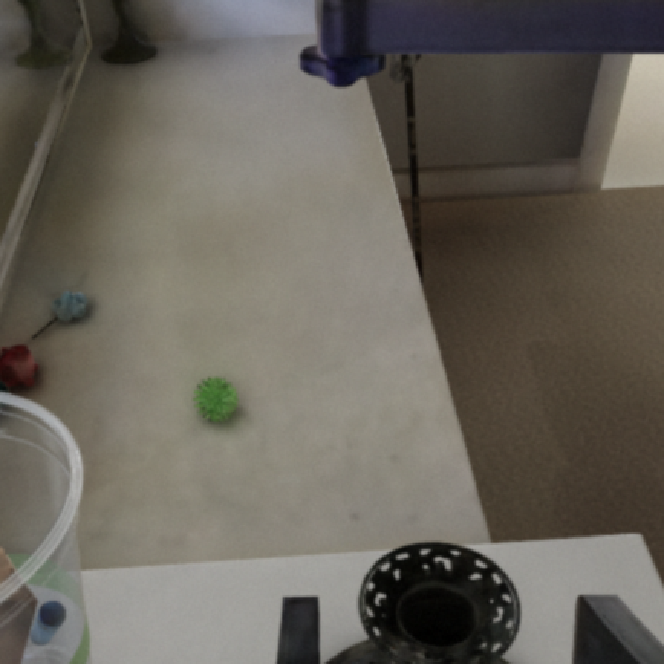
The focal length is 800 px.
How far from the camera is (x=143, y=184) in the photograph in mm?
1080

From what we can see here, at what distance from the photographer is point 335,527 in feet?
1.984

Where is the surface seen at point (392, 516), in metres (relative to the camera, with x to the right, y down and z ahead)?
(0.047, 0.148, 0.613)

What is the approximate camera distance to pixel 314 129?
1.202 m

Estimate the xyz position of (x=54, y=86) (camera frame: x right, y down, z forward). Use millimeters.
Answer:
(-395, -330, 1222)

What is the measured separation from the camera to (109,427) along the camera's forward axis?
70.3cm

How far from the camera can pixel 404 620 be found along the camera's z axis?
0.705ft

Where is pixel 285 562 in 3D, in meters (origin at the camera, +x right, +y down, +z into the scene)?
(-0.020, 0.097, 0.319)

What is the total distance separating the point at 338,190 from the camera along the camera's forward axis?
1.054 m

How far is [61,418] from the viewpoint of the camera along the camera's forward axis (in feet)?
2.344

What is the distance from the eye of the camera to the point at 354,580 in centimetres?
31.1

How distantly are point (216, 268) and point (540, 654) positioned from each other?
68.9cm

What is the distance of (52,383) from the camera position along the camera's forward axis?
75.6 cm
